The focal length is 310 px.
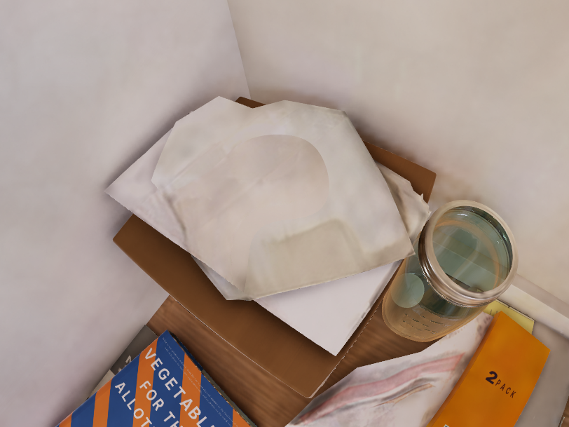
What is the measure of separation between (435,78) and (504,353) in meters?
0.30

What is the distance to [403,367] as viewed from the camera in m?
0.28

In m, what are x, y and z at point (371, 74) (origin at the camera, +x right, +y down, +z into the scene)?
(0.075, -0.117, 0.244)

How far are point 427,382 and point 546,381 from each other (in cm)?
17.9

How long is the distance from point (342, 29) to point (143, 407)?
42.0 cm

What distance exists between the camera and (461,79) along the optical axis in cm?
19.6

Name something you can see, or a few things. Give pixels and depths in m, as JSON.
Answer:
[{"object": "green cylindrical container", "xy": [476, 255], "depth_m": 0.277}, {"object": "crumpled paper packaging", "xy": [352, 223], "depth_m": 0.218}, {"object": "orange box", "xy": [487, 413], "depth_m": 0.243}, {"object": "book", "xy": [158, 404], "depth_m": 0.279}]

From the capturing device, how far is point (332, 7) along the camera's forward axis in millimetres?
210

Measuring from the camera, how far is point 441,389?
28.1cm

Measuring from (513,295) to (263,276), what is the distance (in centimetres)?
32.0

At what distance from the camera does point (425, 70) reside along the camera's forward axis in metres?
0.21

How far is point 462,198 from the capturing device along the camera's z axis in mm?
285

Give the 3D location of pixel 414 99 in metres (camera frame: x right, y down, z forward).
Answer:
(0.110, -0.094, 0.237)

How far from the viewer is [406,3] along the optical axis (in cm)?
17.4

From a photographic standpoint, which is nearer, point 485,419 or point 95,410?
point 485,419

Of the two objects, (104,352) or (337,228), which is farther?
(104,352)

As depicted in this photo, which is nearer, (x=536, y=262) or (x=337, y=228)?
(x=337, y=228)

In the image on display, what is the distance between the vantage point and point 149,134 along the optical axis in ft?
0.84
